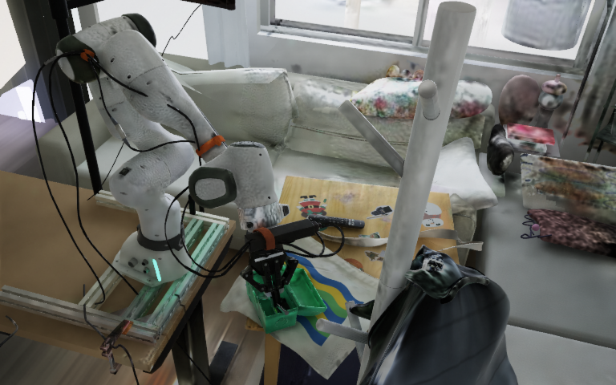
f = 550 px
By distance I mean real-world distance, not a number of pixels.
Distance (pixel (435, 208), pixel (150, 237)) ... 2.6 feet
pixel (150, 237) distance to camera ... 4.9 feet
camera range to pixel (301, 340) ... 3.9 feet
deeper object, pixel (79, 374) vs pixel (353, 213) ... Pixel (79, 374)
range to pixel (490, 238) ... 7.7 feet
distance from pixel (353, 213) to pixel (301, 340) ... 1.6 feet
